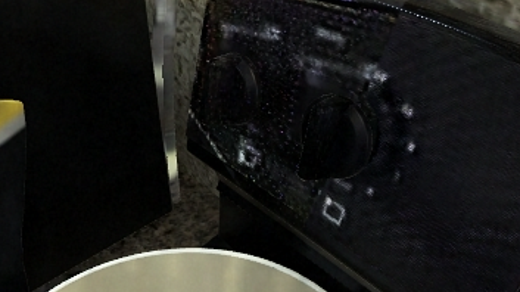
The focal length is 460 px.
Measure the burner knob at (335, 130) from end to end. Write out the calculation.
Real size: about 4.3 cm
Edge pixels: (335, 94), (335, 178)
Size in pixels = 178 - 94 = 84 px
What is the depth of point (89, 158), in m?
0.461
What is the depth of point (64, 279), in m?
0.527
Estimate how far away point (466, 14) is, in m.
0.195
